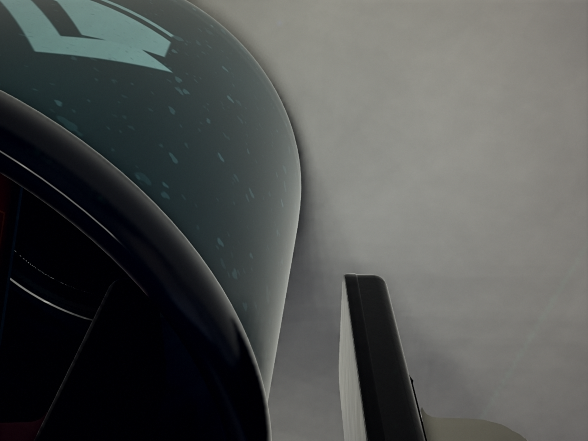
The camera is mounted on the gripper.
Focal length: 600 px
Which is further off, the point at x=495, y=361 or the point at x=362, y=305? the point at x=495, y=361
does the camera sit more than 20 cm from the point at x=231, y=271
Return a boolean. false
For the point at x=291, y=312 and the point at x=192, y=274, whose distance to the camera is larger? the point at x=291, y=312
What's the as-the-crow-flies distance from the point at x=495, y=361 to the point at x=193, y=287? 13.7 cm
